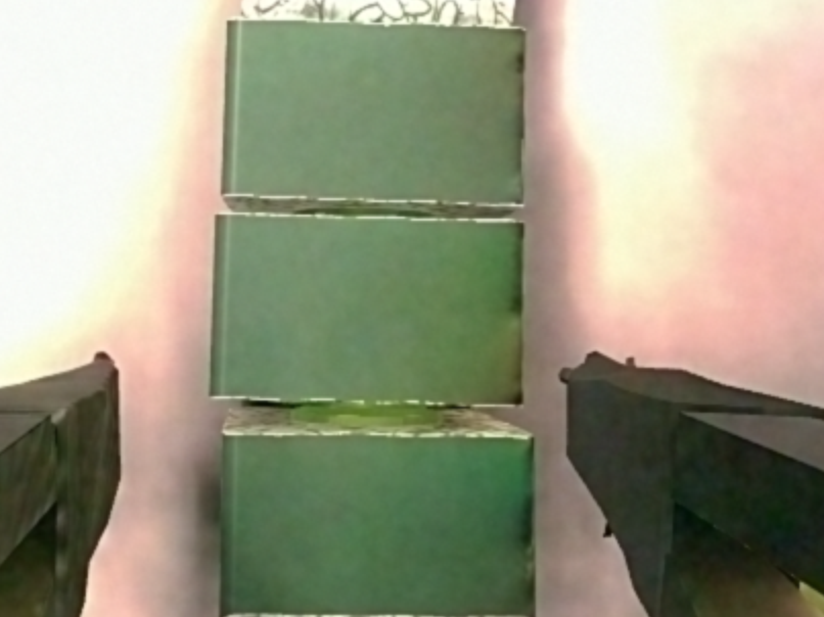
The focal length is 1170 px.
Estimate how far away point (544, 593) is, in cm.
16.6
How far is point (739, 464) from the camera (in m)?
0.101
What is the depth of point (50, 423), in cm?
11.0
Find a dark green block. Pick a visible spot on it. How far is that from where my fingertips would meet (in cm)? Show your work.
Where the fingertips would meet: pixel (338, 384), depth ≈ 14.1 cm
Dark green block: pixel (348, 319), depth ≈ 13.3 cm
Ahead = object depth − fingertip depth = 13.3 − 14.1 = -0.8 cm
Right of the fingertips ≈ 0.1 cm
Down from the fingertips ≈ -0.9 cm
Total distance = √(ahead² + right² + down²) = √((-0.8)² + 0.1² + (-0.9)²) = 1.2 cm
